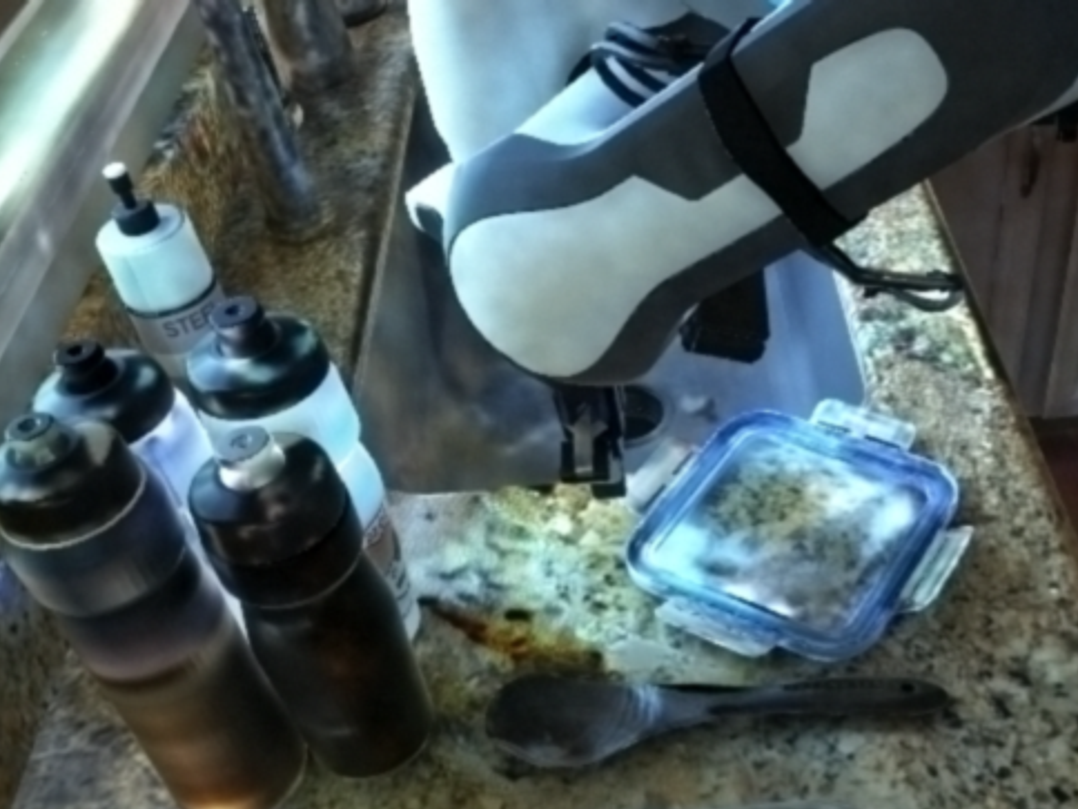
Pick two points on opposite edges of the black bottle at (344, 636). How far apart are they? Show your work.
Actual span ≈ 7.2 cm
Opposite edges: (264, 672), (400, 611)
Span in pixels = √((400 - 264)² + (672 - 611)²) = 149 px
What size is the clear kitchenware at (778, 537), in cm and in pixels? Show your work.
Actual span ≈ 20.8 cm
Opposite edges: (626, 562), (955, 510)
Span in pixels = √((955 - 626)² + (562 - 510)²) = 333 px
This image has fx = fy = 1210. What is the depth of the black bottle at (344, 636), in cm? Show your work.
Depth = focal length × actual span / span in pixels = 1210 × 7.2 / 149 = 58.5 cm
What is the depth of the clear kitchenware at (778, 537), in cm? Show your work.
Depth = focal length × actual span / span in pixels = 1210 × 20.8 / 333 = 75.6 cm
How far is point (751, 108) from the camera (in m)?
0.340
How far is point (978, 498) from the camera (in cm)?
77.2
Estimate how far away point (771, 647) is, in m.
0.696
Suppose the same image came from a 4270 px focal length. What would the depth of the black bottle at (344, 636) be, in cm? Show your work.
Depth = focal length × actual span / span in pixels = 4270 × 7.2 / 149 = 206.3 cm
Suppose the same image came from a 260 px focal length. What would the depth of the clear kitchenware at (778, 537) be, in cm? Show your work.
Depth = focal length × actual span / span in pixels = 260 × 20.8 / 333 = 16.2 cm
